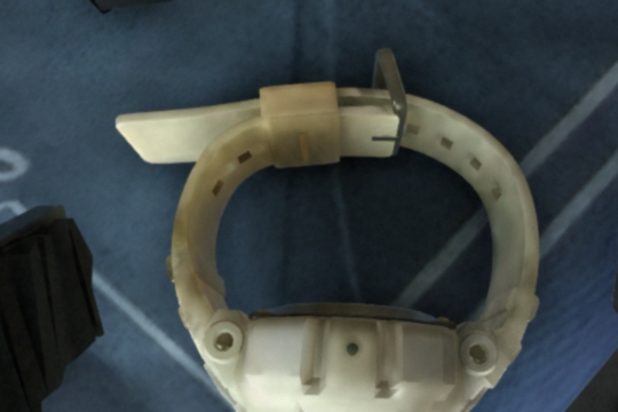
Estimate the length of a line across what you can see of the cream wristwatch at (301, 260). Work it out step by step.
Physical span ≈ 6.0 cm
Edges: (176, 292), (533, 203)
Span in pixels = √((533 - 176)² + (292 - 203)²) = 368 px
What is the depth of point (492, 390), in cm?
11.5
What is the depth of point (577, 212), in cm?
11.8
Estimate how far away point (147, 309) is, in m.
0.115
